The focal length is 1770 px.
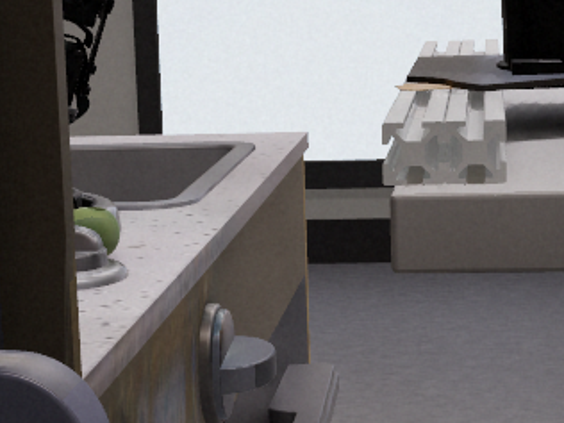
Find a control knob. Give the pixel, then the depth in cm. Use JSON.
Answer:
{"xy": [232, 356], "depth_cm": 79.1}

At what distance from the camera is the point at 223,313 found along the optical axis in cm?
79.3

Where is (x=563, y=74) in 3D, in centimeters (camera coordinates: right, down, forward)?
(10.7, -5.2, 67.9)

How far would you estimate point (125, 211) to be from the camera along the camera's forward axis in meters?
0.878

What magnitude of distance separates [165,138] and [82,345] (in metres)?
0.609

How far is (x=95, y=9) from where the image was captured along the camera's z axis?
95.2 cm

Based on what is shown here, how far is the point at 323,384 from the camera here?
1.050m

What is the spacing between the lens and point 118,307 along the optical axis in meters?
0.649

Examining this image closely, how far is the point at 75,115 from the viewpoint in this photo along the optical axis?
967mm

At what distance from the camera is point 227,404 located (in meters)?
0.795

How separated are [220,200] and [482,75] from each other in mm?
248

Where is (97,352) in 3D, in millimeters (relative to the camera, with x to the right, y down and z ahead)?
(-61, 46, 579)

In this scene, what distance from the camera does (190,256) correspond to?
2.457ft
